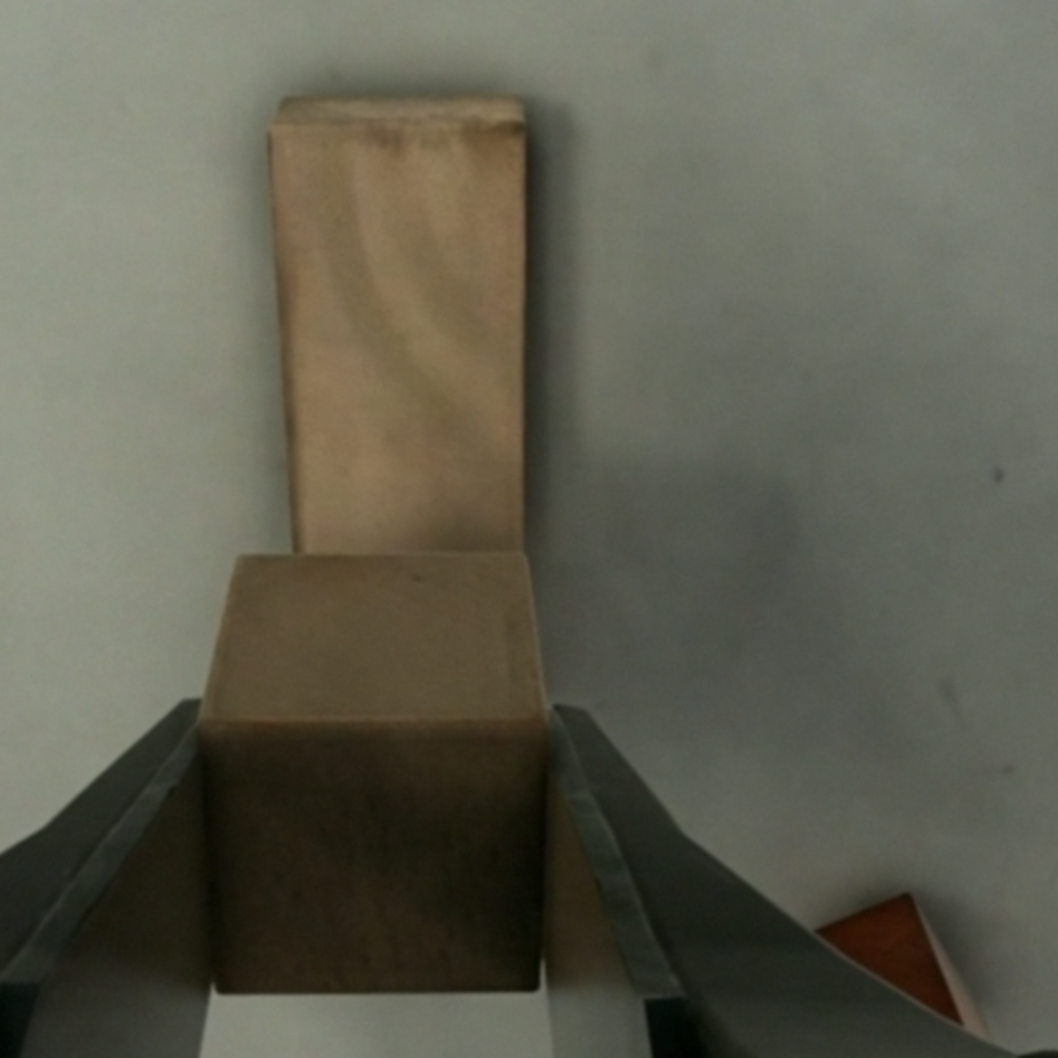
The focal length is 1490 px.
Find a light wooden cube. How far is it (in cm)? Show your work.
Location: (397, 728)
Opposite edges: (372, 554), (372, 994)
Size in the image = 994 - 554 = 440 px
Real size: about 4.1 cm
Distance = focal length * real size / size in the image = 1490 * 4.1 / 440 = 13.9 cm
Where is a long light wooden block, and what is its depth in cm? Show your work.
Location: (360, 235)
Opposite edges: (279, 325), (522, 322)
Size in the image = sqrt((522 - 279)^2 + (325 - 322)^2) = 243 px
Real size: about 3.0 cm
Distance = focal length * real size / size in the image = 1490 * 3.0 / 243 = 18.4 cm
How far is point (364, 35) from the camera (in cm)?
18.4
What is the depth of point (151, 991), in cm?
11.2
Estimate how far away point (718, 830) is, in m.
0.230
